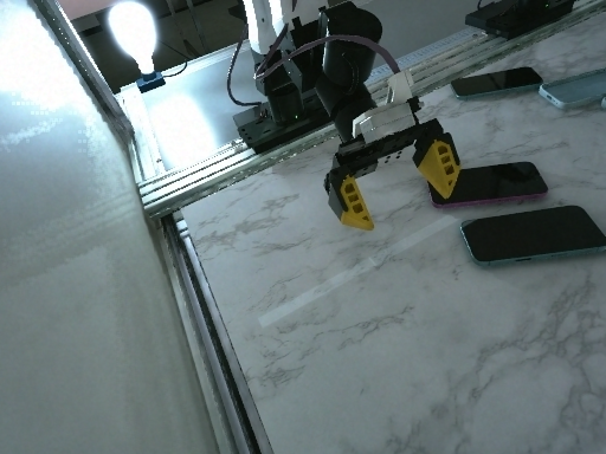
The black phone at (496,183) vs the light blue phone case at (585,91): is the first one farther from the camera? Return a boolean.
False
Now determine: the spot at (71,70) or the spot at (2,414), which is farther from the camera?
The spot at (71,70).
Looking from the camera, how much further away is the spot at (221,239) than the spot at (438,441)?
~23.2 centimetres.
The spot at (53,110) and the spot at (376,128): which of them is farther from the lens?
The spot at (53,110).
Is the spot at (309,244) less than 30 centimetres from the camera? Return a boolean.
False
